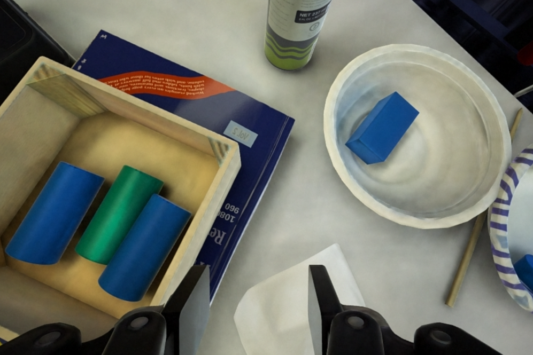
What direction, left or right, puts the gripper in line with the blue cylinder at (x=155, y=228)? Tell me briefly.
Looks like left.

In the hand cam, gripper up or down to aim squarely at the chopstick at (x=450, y=301)? Answer in a sentence.
It has to go down to point at the chopstick at (x=450, y=301).

For alignment with the blue block at (x=388, y=128), what lateral step should the arm take? Tell me briefly.
Estimate: 10.5 cm right.

how much the gripper must go left-right, up-down and front-back for touching the white bowl at (x=462, y=160)? Answer in a sentence.
It needs 17.7 cm right, 4.1 cm up and 15.0 cm forward.

What's the hand-relative offset to the green cylinder at (x=116, y=225)? Reply in plain English.
9.3 cm left, 0.6 cm up and 6.7 cm forward to reach the green cylinder at (x=116, y=225).

does the gripper need to shift right to line up with the chopstick at (x=450, y=301)
True or false?
True

